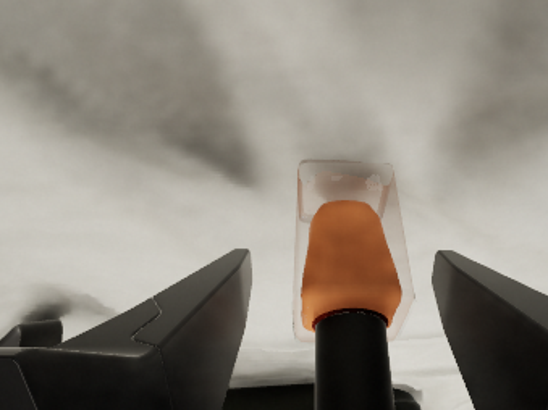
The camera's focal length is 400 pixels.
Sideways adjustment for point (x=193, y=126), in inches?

left 1.5 inches

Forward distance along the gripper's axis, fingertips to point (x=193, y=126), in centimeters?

0.7 centimeters

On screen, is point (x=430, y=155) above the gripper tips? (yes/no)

yes

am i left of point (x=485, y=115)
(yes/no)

yes

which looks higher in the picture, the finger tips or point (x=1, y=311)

the finger tips

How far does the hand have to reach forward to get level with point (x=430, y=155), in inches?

0.6 inches

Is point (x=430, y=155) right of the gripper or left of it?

right

